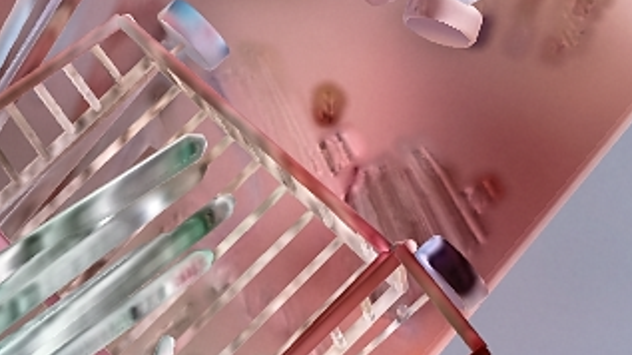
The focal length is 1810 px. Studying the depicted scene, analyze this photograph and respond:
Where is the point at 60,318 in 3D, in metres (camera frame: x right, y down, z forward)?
(-0.083, 0.046, 0.594)

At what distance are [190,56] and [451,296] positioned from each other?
0.142 meters

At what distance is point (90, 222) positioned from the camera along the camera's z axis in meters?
0.614

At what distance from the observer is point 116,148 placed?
68.9 centimetres

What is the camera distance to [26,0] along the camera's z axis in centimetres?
71.9

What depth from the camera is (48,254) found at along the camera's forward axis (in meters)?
0.607

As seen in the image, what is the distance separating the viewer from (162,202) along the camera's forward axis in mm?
624

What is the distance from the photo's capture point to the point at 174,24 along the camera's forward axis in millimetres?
699

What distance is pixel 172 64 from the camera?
25.03 inches

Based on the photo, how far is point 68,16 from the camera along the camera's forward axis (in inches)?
27.90

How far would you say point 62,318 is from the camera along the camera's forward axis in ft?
1.950

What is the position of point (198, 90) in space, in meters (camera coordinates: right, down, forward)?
(-0.041, -0.030, 0.633)

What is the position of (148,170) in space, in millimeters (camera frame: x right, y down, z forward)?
(-57, -2, 617)
